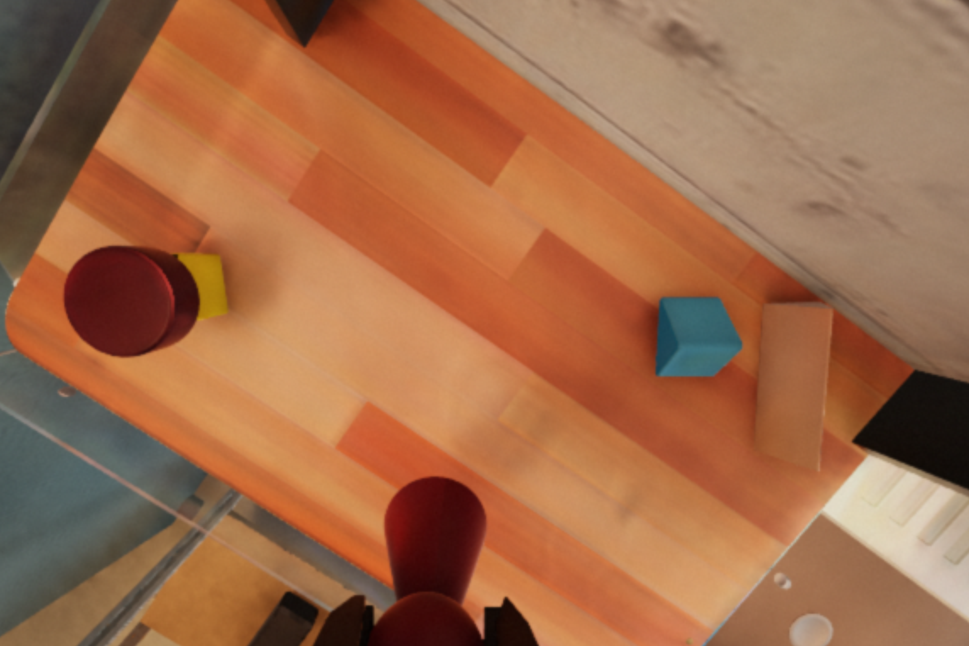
Tell me the distance from the viewpoint to the blue triangular block located at [707, 343]. Measure in mm.
approx. 176 mm
Give me the depth of the long plain block located at [783, 400]. Measure in mm.
approx. 188 mm
What's the physical length of the long plain block located at [783, 400], in mm?
approx. 76 mm
Estimate how far from the lens the dark red cylinder is. Measure in mm.
approx. 149 mm
